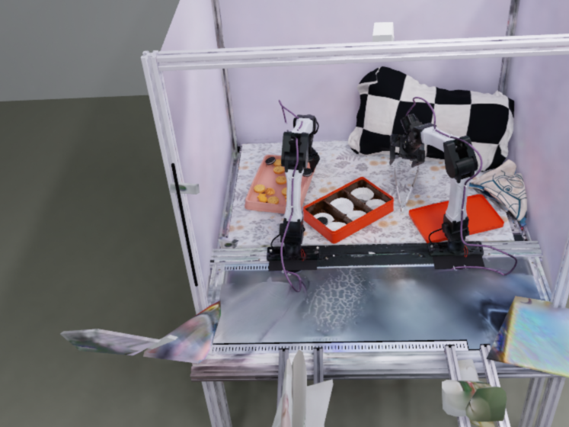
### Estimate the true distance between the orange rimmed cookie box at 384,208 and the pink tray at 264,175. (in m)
Approximately 0.57 metres.

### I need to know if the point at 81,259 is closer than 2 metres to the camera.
no

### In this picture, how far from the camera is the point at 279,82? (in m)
Close to 3.09 metres.

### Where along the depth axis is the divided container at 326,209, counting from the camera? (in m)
I'd estimate 2.84 metres.

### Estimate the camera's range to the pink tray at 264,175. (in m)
About 3.03 metres from the camera.

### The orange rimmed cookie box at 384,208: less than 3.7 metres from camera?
yes

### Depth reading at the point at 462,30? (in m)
I'd say 2.90 metres.

